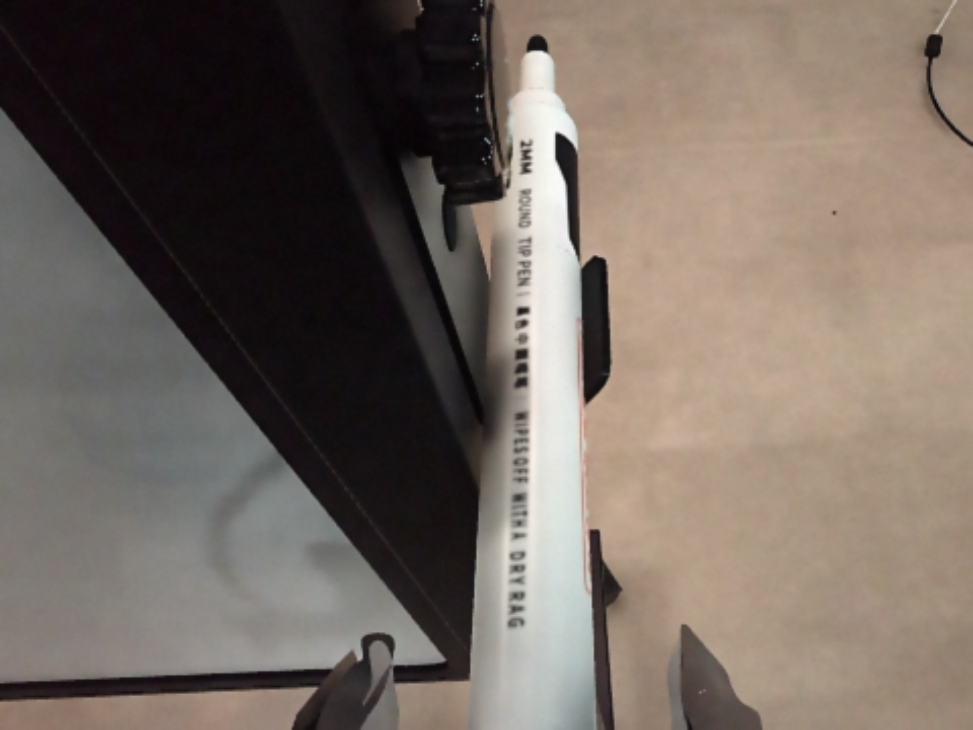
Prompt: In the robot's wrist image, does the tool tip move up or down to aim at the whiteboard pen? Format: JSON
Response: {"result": "up"}

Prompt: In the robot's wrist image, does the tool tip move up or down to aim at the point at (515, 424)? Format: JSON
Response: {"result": "up"}

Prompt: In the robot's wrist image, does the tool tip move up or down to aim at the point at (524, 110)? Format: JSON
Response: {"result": "up"}

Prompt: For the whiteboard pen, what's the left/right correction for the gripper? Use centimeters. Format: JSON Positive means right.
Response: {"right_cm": -0.1}

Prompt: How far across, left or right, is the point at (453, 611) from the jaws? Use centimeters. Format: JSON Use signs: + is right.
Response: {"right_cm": -2.3}

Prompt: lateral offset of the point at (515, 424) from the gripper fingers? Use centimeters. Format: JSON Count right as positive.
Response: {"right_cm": -0.3}

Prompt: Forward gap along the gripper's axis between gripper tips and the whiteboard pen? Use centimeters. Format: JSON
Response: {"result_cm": 2.9}

